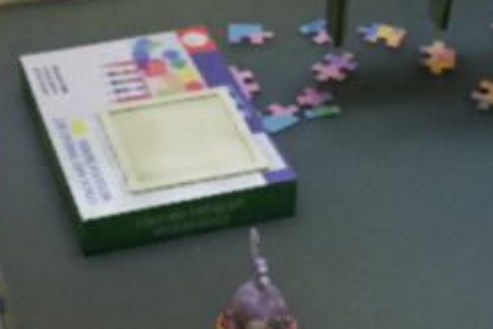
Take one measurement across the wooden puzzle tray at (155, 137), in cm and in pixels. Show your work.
Real span ≈ 10.9 cm
Edge pixels: (112, 151), (248, 127)
Apparent span = √((248 - 112)² + (151 - 127)²) = 138 px
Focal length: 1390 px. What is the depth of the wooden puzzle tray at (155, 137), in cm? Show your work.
Depth = focal length × real span / apparent span = 1390 × 10.9 / 138 = 109.8 cm
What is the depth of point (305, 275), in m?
1.00
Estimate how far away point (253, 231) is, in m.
0.89
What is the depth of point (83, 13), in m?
1.30
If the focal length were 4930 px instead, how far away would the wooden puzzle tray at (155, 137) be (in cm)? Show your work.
Depth = focal length × real span / apparent span = 4930 × 10.9 / 138 = 389.4 cm
